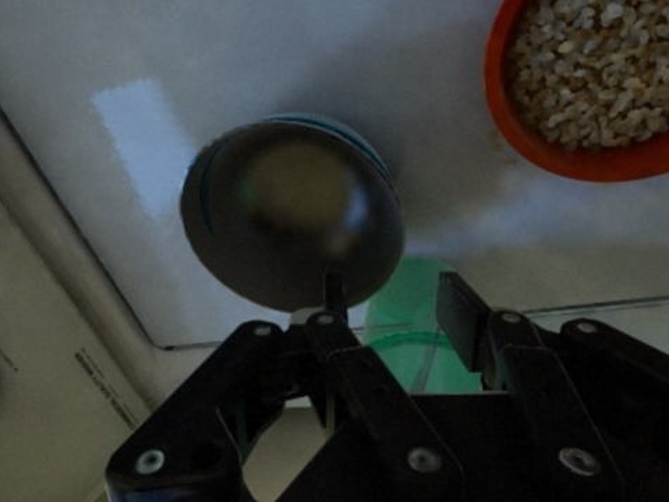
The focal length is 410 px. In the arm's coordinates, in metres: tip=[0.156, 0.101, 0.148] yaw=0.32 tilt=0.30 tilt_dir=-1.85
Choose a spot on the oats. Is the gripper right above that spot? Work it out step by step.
Oats: at (637, 35)
Going straight down, the gripper lands at: (389, 218)
Offset right in the image ≈ 0.095 m
Offset up in the image ≈ 0.087 m
Image right, in the arm's axes = (cos(yaw), sin(yaw)) = (cos(0.32), sin(0.32)) = (0.949, 0.315)
Image up, in the arm's axes = (-sin(yaw), cos(yaw)) = (-0.315, 0.949)
Move = offset right × image right + offset up × image up = 0.095 × (0.949, 0.315) + 0.087 × (-0.315, 0.949) = (0.063, 0.112) m
Goal = tip + move = (0.156, 0.101) + (0.063, 0.112) = (0.219, 0.213) m
Length of the move = √(0.063² + 0.112²) = 0.129 m
Lined up (within 0.02 m)? 0.129 ≥ 0.02, so no
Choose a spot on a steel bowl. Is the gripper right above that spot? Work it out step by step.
Steel bowl: at (305, 212)
Going straight down, the gripper lands at: (389, 218)
Offset right in the image ≈ -0.051 m
Offset up in the image ≈ -0.016 m
Image right, in the arm's axes = (cos(yaw), sin(yaw)) = (cos(0.32), sin(0.32)) = (0.949, 0.315)
Image up, in the arm's axes = (-sin(yaw), cos(yaw)) = (-0.315, 0.949)
Move = offset right × image right + offset up × image up = -0.051 × (0.949, 0.315) + (-0.016) × (-0.315, 0.949) = (-0.043, -0.031) m
Goal = tip + move = (0.156, 0.101) + (-0.043, -0.031) = (0.113, 0.070) m
Length of the move = √((-0.043)² + (-0.031)²) = 0.053 m
Lined up (within 0.02 m)? 0.053 ≥ 0.02, so no
